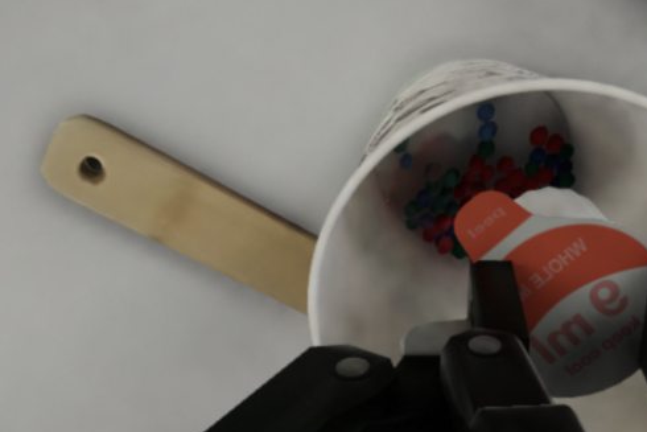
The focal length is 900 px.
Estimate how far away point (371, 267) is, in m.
0.235
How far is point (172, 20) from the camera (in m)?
0.263
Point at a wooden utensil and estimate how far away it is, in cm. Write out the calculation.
Location: (215, 234)
Opposite edges: (169, 248), (205, 175)
Apparent size = sqrt((205 - 169)**2 + (248 - 175)**2) = 81 px
True size ~ 2.6 cm
Depth = focal length * true size / apparent size = 900 * 2.6 / 81 = 28.9 cm
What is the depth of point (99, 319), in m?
0.305
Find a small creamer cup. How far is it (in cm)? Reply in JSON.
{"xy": [567, 260], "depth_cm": 15.7}
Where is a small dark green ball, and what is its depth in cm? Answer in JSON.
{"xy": [564, 155], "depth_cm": 26.5}
